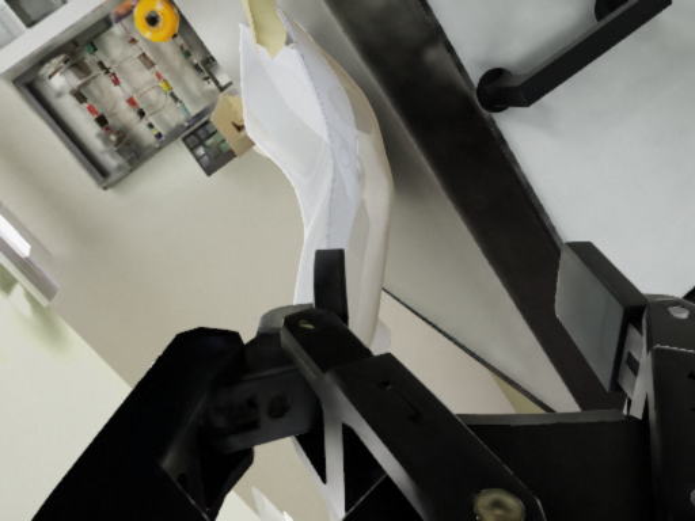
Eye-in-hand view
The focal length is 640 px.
[request] Give the 3D distance separating point x=327, y=357 and point x=543, y=120. Use cm. Write numbers in words.
[reply] twenty-four centimetres
[request] Estimate the extra distance from the camera to point x=673, y=25 compared with point x=629, y=384. Use cm. Write numbers in words.
[reply] nineteen centimetres
[request] is point x=327, y=357 closer than 6 centimetres to the camera
[reply] nope
